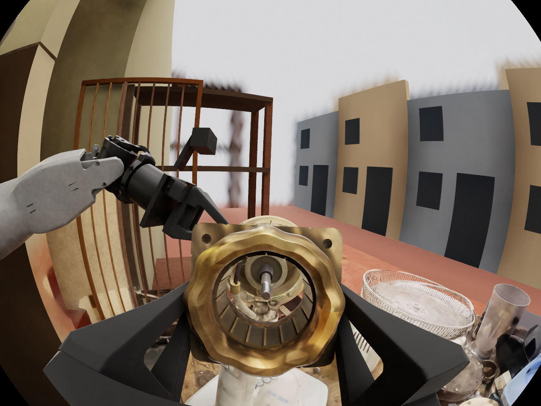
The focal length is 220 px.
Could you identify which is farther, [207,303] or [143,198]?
[143,198]

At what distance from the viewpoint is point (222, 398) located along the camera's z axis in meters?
0.20

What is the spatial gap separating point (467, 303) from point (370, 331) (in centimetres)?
77.1

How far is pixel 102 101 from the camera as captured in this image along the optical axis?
0.81 metres

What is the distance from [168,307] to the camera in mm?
70

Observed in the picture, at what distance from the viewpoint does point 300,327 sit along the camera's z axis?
0.299ft

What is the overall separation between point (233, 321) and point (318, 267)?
0.06 meters

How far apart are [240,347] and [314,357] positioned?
33 millimetres

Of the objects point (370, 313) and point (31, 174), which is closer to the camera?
point (370, 313)

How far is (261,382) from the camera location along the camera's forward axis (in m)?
0.32

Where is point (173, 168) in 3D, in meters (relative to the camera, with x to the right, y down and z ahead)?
(-0.516, -0.185, 1.062)

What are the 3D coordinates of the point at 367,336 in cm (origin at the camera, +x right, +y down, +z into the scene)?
(3.5, 4.7, 6.1)

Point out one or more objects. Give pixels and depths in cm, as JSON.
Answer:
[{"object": "motor stator", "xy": [257, 355], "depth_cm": 7.9}, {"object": "silver metal cup", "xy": [495, 303], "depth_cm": 26.8}, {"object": "white wire fan guard", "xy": [386, 303], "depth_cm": 43.2}]

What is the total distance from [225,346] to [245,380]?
0.18 metres

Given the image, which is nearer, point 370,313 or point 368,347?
point 370,313

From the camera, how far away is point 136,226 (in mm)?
1243

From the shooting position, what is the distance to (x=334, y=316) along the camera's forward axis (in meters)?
0.07

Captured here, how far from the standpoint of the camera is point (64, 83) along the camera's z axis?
674 millimetres
